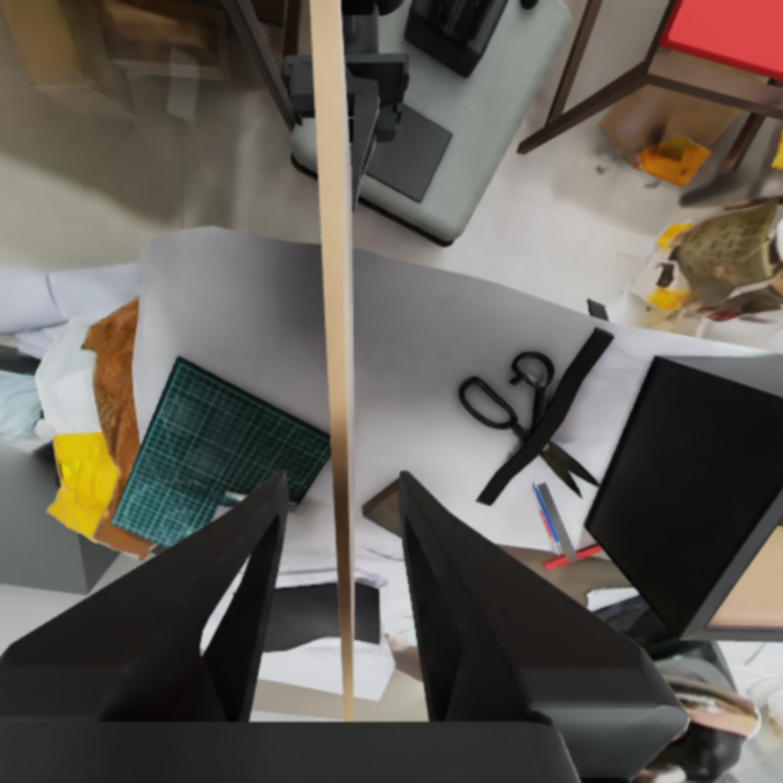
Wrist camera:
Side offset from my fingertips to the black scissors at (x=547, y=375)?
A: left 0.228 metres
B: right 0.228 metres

B: right 0.228 metres

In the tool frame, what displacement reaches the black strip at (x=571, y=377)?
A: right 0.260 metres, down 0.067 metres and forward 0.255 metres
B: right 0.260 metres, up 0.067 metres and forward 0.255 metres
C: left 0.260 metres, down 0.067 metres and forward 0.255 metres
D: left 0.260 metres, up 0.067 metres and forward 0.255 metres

A: right 0.260 metres, down 0.067 metres and forward 0.255 metres

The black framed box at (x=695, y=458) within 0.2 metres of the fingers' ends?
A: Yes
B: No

B: No

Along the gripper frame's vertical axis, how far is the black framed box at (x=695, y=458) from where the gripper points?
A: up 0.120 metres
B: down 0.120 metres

B: down 0.120 metres

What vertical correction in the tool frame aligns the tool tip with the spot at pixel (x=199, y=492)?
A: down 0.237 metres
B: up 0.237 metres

A: down 0.237 metres

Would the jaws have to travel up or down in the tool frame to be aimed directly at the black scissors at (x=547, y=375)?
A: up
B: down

B: down

